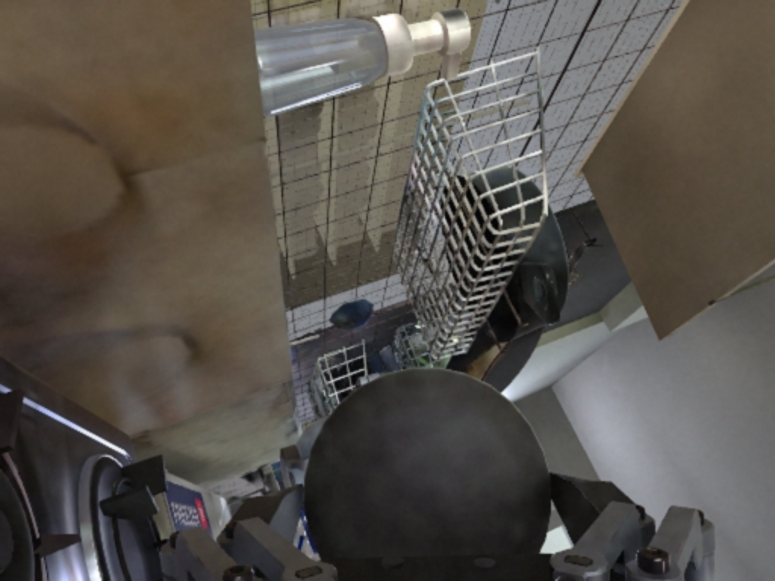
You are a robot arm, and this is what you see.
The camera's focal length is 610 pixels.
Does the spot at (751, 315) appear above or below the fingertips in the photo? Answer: In the photo, the spot at (751, 315) is above the fingertips.
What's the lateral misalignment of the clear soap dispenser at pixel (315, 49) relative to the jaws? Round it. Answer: Approximately 7 cm left.
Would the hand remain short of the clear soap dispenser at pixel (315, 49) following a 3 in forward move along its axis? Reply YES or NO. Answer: YES
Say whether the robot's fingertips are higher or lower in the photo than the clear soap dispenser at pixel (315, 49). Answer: The robot's fingertips are lower in the photo.
